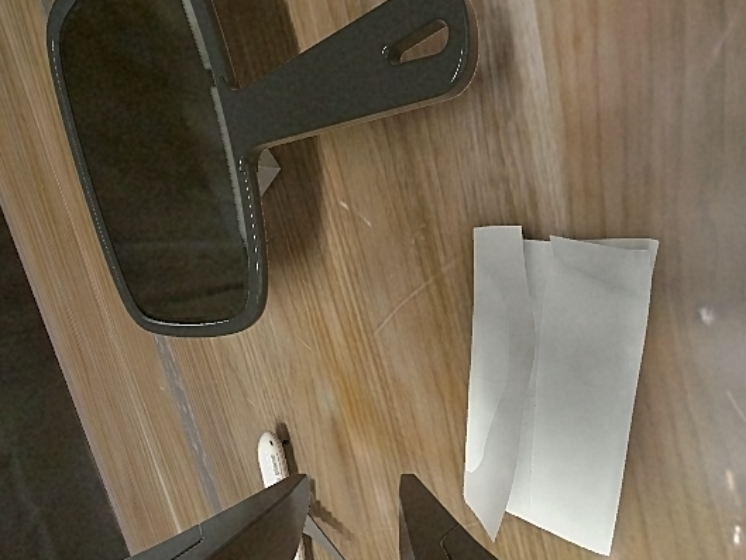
<question>How far is it from the fingertips to the black hand mirror at pixel (181,154)?</question>
<answer>Roughly 18.0 centimetres.</answer>
<question>Suppose you drive the end effector forward by 20 centimetres. Would you still come up short of the white paper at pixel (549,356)?</question>
<answer>No.</answer>
<question>How far left/right must the TCP travel to sit in line with the white paper?</question>
<answer>Right: 7.4 centimetres.</answer>
